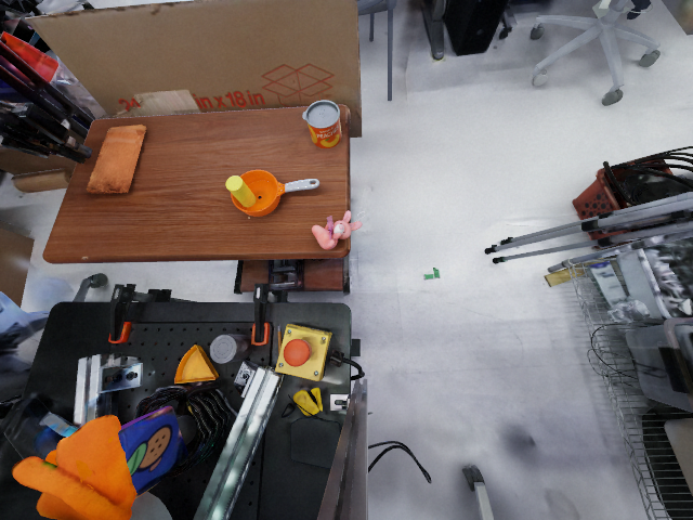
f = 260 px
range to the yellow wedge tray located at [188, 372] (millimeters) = 445
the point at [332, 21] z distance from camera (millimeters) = 460
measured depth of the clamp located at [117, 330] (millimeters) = 467
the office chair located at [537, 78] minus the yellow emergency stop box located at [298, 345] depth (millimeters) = 1067
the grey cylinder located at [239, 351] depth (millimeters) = 406
